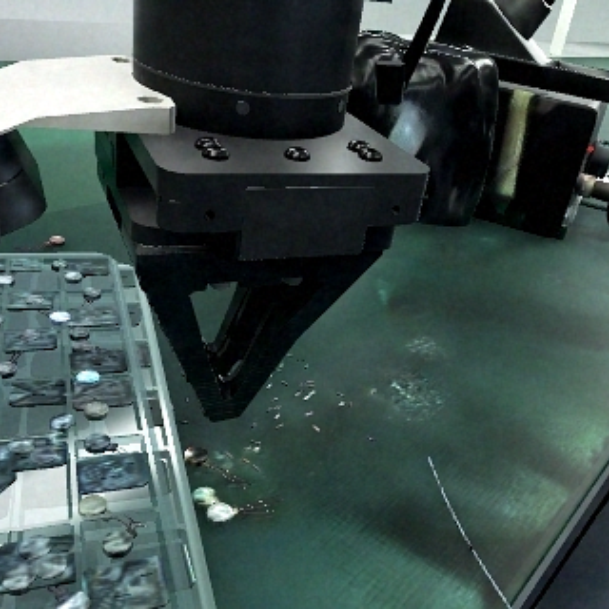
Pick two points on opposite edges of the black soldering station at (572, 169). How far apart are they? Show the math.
Physical span: about 9.9 cm
Edges: (559, 239), (586, 99)
Span in the image = sqrt((586 - 559)^2 + (239 - 99)^2) = 143 px
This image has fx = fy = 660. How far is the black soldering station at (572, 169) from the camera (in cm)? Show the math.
Depth = focal length * physical span / span in the image = 660 * 9.9 / 143 = 45.7 cm
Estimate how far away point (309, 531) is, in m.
0.206
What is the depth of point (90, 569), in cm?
17.1
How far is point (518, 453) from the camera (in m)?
0.256
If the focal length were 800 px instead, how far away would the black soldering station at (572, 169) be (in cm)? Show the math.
Depth = focal length * physical span / span in the image = 800 * 9.9 / 143 = 55.4 cm
